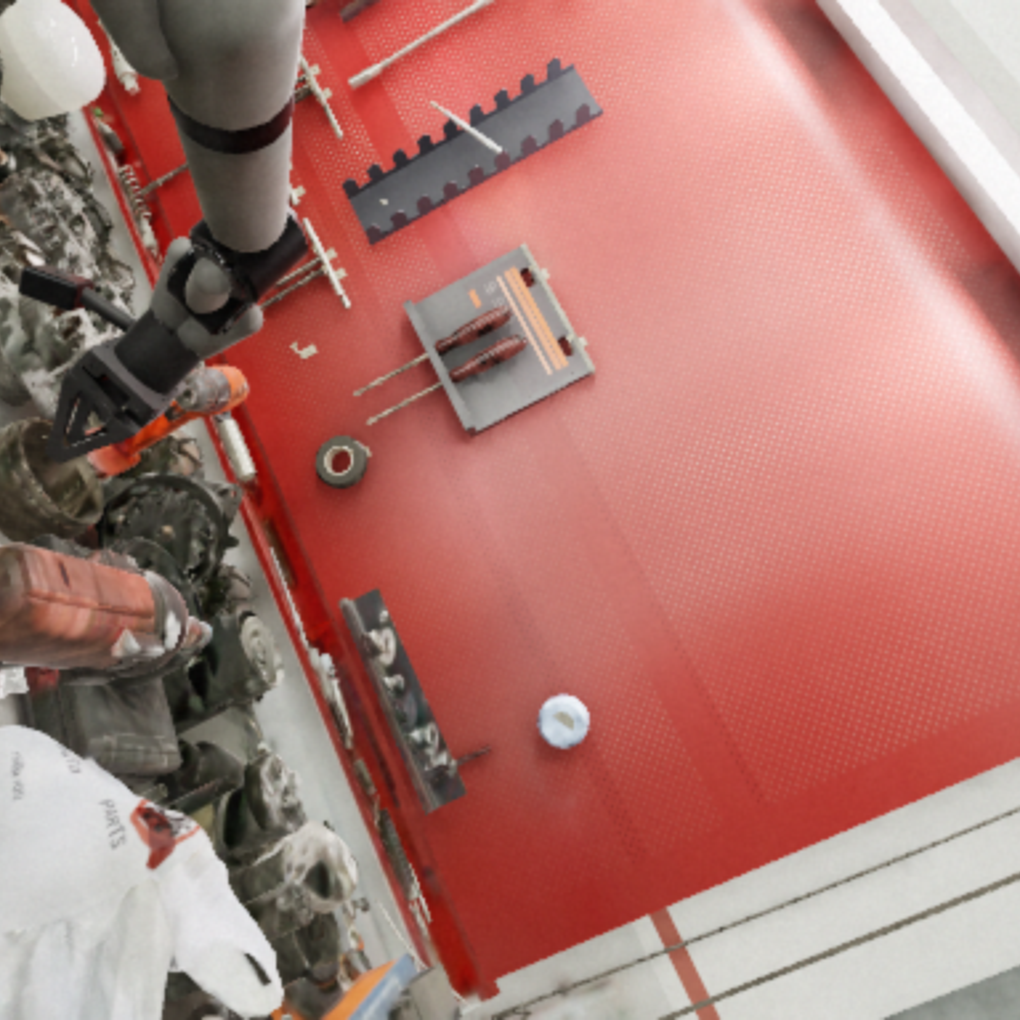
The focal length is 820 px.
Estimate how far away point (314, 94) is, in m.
1.102
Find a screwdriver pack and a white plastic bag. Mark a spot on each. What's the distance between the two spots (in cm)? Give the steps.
Screwdriver pack: at (490, 399), depth ~ 96.9 cm
White plastic bag: at (30, 941), depth ~ 48.7 cm
Gap across the image ~ 49.6 cm
Depth gap = 96.9 - 48.7 = 48.2 cm
Straight-line distance = sqrt(gap across the image**2 + depth gap**2) = sqrt(49.6**2 + 48.2**2) = 69.2 cm
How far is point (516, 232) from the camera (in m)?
1.013
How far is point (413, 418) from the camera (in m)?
1.002
